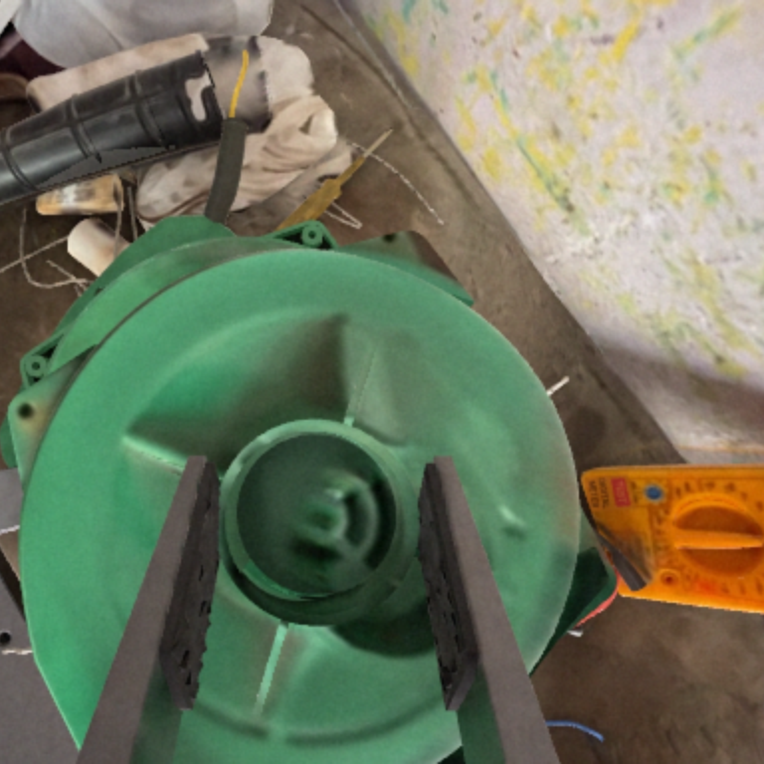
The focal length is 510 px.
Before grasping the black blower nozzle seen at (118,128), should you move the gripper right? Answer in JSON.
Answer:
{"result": false}
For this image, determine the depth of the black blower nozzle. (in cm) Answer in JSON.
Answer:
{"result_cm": 26.2}
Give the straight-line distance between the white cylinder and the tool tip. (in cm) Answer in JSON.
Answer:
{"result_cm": 24.3}
